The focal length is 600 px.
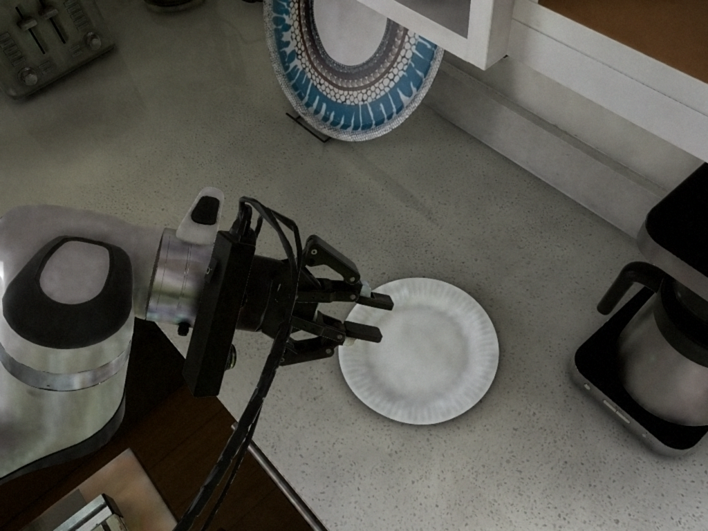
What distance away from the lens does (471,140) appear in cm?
108.6

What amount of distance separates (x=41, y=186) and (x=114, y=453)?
37.86 inches

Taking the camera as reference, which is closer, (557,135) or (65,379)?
(65,379)

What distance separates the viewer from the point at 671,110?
0.37 meters

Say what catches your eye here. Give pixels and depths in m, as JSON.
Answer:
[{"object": "steel carafe", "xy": [678, 368], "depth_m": 0.656}, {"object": "long metal bar", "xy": [272, 473], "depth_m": 0.857}]

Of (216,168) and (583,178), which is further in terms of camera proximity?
(216,168)

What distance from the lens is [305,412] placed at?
2.714ft

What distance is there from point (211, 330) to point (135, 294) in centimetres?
8.5

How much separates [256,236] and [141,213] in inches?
23.65

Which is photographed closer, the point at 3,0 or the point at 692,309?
the point at 692,309

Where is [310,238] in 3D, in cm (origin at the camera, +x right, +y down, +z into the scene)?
(-4.2, -2.6, 57.0)

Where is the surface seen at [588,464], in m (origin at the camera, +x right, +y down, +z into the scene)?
(0.297, 0.252, 0.757)

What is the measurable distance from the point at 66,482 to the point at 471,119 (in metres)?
1.51

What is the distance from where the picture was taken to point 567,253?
36.79 inches

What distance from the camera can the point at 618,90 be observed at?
0.39m

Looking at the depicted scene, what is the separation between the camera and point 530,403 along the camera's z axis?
0.81 m

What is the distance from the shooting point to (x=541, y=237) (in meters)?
0.95

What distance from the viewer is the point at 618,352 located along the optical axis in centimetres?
76.2
